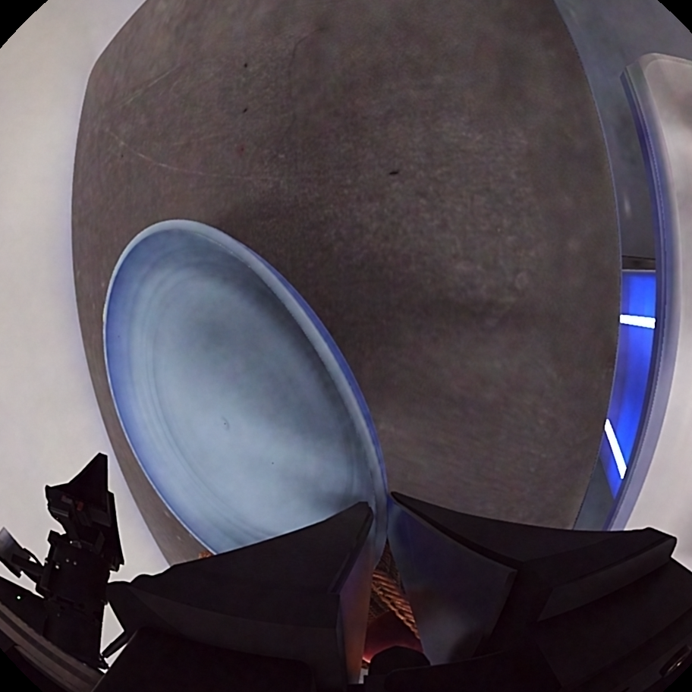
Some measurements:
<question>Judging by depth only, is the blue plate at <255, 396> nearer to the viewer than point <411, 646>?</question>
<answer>yep</answer>
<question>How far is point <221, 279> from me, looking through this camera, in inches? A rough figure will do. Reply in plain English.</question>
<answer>The depth of point <221, 279> is 5 inches.</answer>
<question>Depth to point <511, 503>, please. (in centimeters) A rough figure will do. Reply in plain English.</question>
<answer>The estimated depth of point <511, 503> from the camera is 18 centimeters.</answer>
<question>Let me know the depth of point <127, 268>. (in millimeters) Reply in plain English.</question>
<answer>The distance from the camera to point <127, 268> is 135 millimeters.</answer>
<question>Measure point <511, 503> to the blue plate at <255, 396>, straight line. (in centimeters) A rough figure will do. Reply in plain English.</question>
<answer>The Euclidean distance from point <511, 503> to the blue plate at <255, 396> measures 18 centimeters.</answer>
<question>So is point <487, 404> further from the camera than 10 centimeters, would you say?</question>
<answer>yep</answer>
